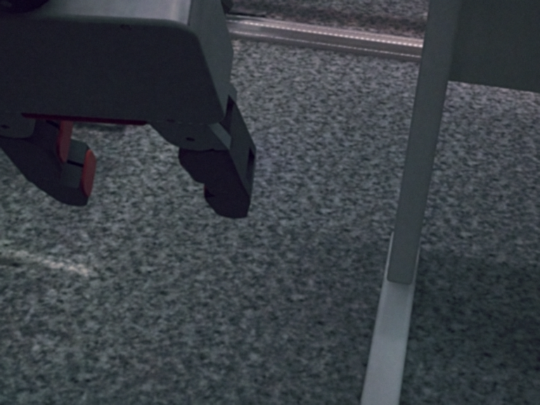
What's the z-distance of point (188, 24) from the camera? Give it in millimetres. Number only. 418
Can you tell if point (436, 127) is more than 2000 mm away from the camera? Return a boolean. false
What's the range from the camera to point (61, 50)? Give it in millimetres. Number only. 450
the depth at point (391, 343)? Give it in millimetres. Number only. 1243
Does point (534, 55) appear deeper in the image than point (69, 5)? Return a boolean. true
